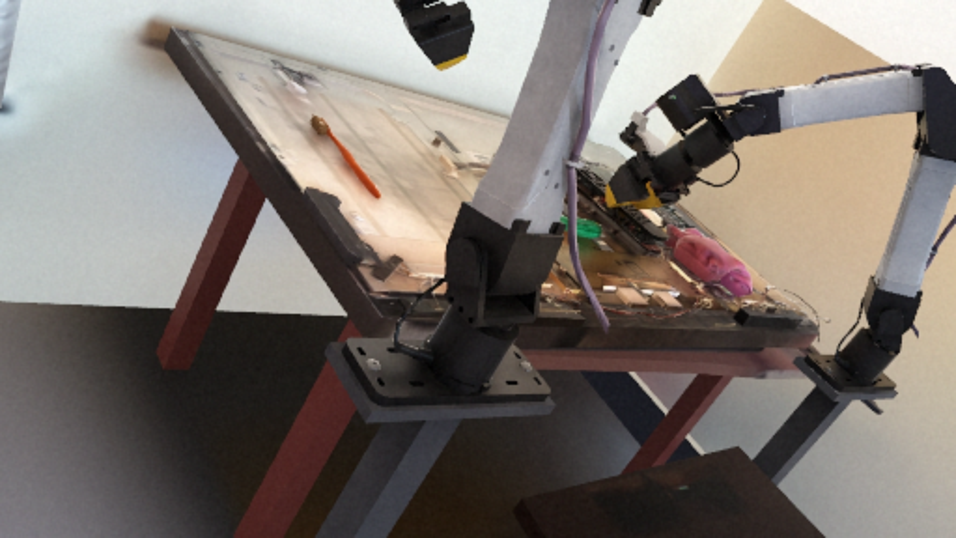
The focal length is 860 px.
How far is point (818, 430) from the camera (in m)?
1.32
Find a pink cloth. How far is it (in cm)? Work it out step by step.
Pixel: (712, 262)
Opposite edges: (666, 225), (749, 294)
Size in the image = sqrt((749 - 666)^2 + (294 - 225)^2) = 108 px
Physical size ≈ 16.9 cm
Distance = focal length * physical size / size in the image = 860 * 16.9 / 108 = 134.6 cm
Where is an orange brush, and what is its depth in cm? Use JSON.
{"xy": [365, 178], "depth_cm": 103.3}
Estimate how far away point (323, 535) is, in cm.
83.1
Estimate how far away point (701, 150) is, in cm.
124.7
